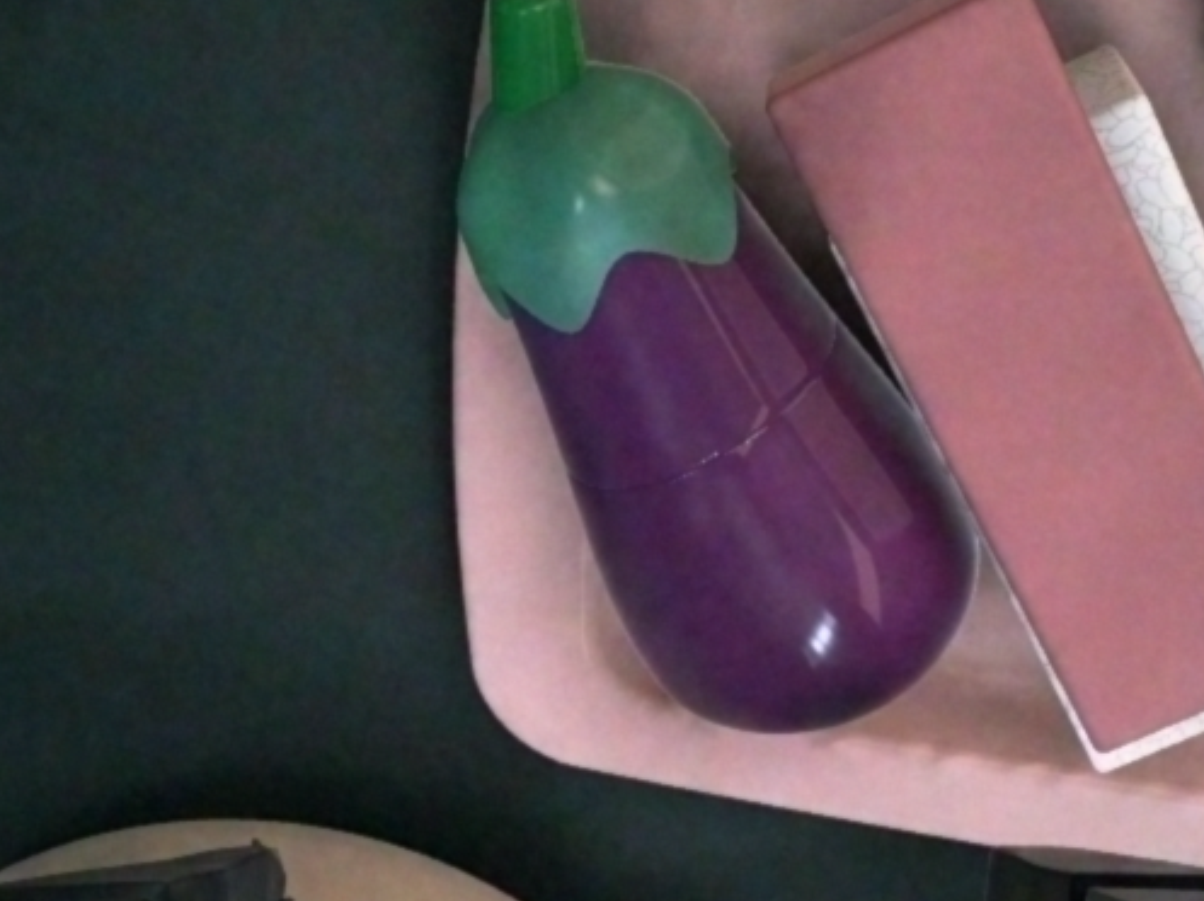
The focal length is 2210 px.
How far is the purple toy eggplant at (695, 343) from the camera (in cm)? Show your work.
Physical size ≈ 2.9 cm
Opposite edges: (547, 418), (812, 285)
Size in pixels = √((812 − 547)² + (418 − 285)²) = 297 px
Depth = focal length × physical size / size in pixels = 2210 × 2.9 / 297 = 21.6 cm
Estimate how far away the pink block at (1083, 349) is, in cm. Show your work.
Physical size ≈ 2.5 cm
Opposite edges: (928, 427), (1172, 305)
Size in pixels = √((1172 − 928)² + (427 − 305)²) = 273 px
Depth = focal length × physical size / size in pixels = 2210 × 2.5 / 273 = 20.2 cm
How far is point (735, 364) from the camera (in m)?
0.208
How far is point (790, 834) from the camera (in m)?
0.275
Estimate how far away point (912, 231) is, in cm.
20.3
